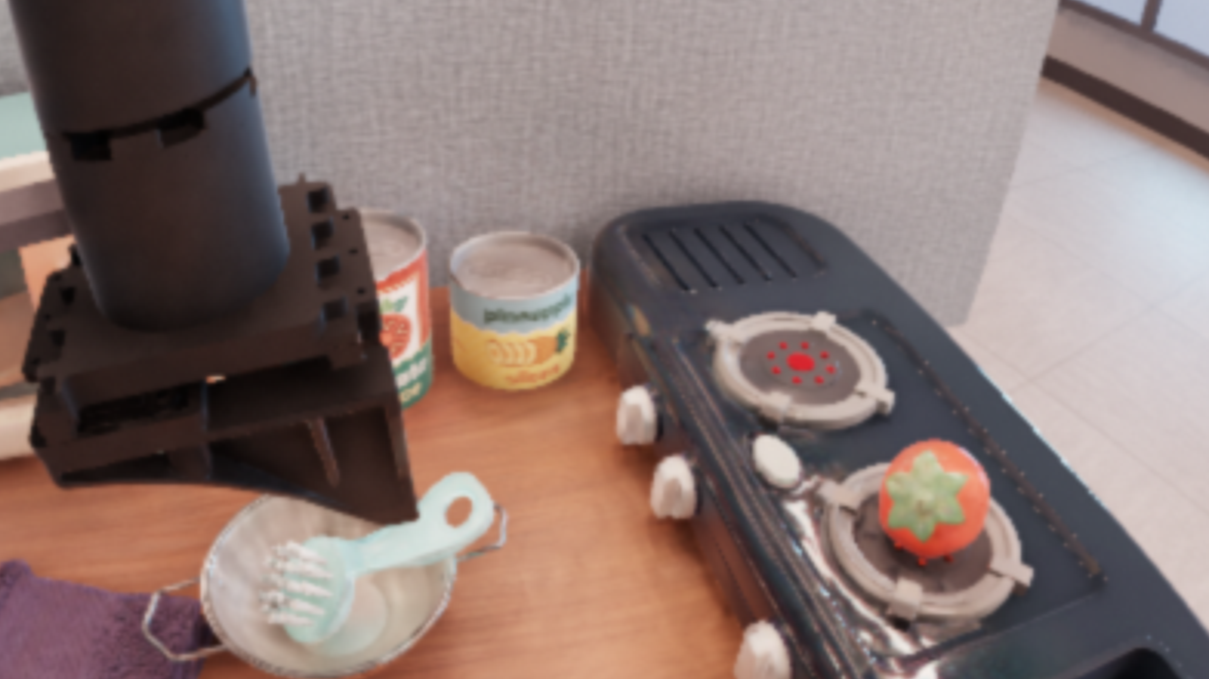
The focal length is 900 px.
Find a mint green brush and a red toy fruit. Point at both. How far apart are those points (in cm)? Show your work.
Mint green brush: at (337, 563), depth: about 31.0 cm
Red toy fruit: at (926, 507), depth: about 29.6 cm
Offset in the image plane: about 21.1 cm
Depth offset = 31.0 - 29.6 = 1.4 cm
Distance = sqrt(offset in the image plane^2 + depth offset^2) = sqrt(21.1^2 + 1.4^2) = 21.1 cm
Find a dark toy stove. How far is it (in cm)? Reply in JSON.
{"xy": [1022, 668], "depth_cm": 28.0}
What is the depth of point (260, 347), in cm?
20.6
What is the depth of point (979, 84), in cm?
57.9
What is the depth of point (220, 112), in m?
0.18
